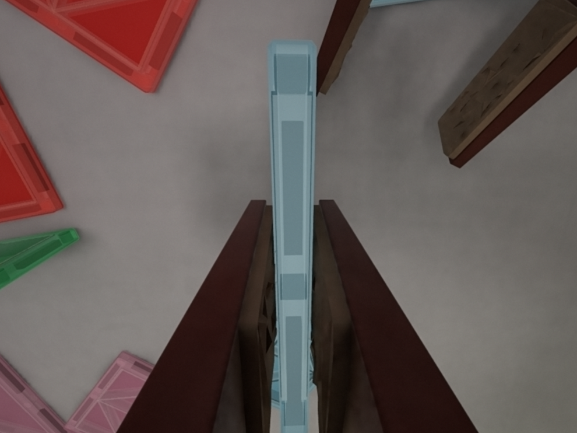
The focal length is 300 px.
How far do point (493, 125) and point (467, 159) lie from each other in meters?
0.011

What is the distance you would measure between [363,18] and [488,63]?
0.142 ft

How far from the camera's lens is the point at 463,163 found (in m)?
0.086

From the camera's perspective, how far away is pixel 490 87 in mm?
79

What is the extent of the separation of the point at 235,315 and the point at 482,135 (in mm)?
82

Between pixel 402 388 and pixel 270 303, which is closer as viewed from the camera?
pixel 402 388

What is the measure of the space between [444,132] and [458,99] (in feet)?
0.038

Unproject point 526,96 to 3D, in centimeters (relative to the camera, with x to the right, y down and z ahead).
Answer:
(5.8, -2.9, 7.0)

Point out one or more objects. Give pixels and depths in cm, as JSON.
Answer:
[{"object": "blue square tile", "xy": [294, 356], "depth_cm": 5.4}]

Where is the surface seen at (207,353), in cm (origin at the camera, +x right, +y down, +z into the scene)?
(-0.7, 1.2, 2.6)

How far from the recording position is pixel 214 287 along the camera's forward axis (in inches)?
1.40

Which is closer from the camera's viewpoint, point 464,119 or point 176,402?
point 176,402

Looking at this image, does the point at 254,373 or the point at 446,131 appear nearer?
the point at 254,373

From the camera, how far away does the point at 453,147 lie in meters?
0.085

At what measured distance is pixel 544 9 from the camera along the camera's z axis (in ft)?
0.231

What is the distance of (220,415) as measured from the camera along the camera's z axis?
22mm

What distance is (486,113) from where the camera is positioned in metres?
0.076

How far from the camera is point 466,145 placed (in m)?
0.082
